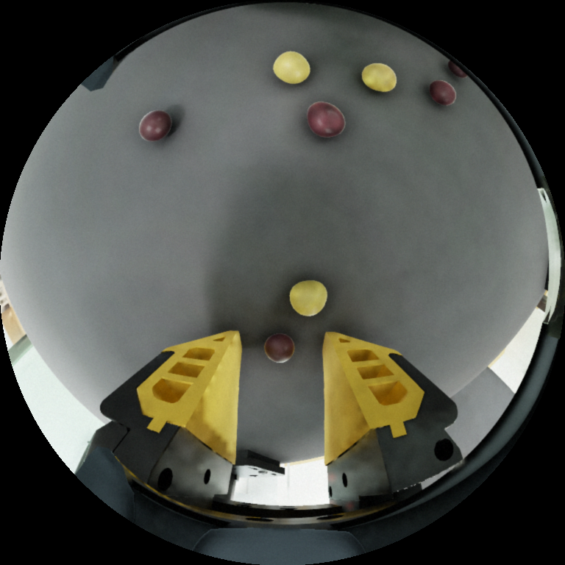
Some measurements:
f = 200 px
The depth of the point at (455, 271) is 80 millimetres.
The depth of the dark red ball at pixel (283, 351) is 82 millimetres.
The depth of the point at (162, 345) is 100 millimetres.
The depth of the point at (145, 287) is 85 millimetres.
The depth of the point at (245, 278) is 82 millimetres.
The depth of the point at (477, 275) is 80 millimetres.
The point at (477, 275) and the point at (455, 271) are 26 millimetres apart.
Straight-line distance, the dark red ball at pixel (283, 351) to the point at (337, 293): 35 millimetres.
